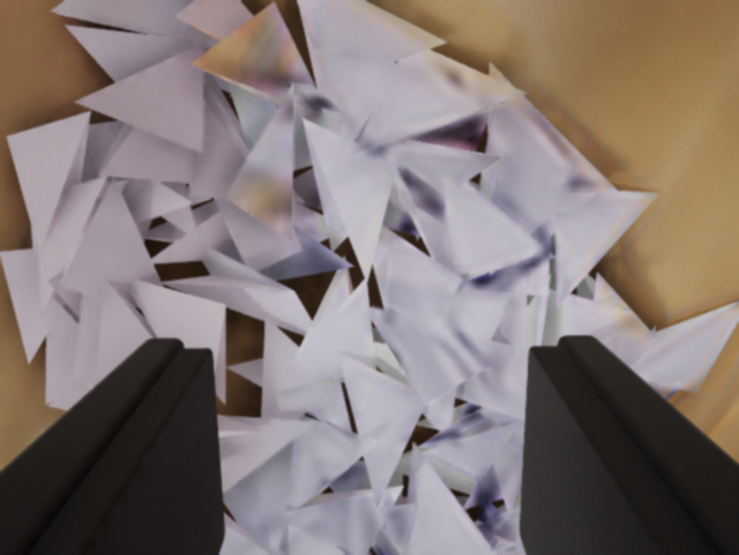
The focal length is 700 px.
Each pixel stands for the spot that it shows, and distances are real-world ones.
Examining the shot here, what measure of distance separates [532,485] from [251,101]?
0.08 meters

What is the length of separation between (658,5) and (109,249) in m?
0.10

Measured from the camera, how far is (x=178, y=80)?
10.9 cm

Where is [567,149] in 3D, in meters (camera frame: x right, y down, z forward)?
(0.034, -0.022, 0.121)

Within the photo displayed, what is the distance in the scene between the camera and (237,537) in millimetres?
135

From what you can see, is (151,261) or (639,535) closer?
(639,535)

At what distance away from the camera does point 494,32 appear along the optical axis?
0.392ft

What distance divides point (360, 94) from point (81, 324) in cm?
6.2

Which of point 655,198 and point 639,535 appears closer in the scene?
point 639,535

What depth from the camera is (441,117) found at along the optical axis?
0.12 meters

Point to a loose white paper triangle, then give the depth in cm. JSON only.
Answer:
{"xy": [589, 231], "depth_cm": 12.5}

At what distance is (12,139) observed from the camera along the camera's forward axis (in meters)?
0.12

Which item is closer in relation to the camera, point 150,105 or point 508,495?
point 150,105

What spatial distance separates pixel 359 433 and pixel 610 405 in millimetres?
78

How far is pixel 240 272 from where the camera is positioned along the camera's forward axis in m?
0.12

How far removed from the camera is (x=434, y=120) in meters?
0.12

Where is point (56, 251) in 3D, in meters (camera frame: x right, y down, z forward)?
(-0.053, -0.004, 0.118)

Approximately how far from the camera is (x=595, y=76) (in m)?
0.12
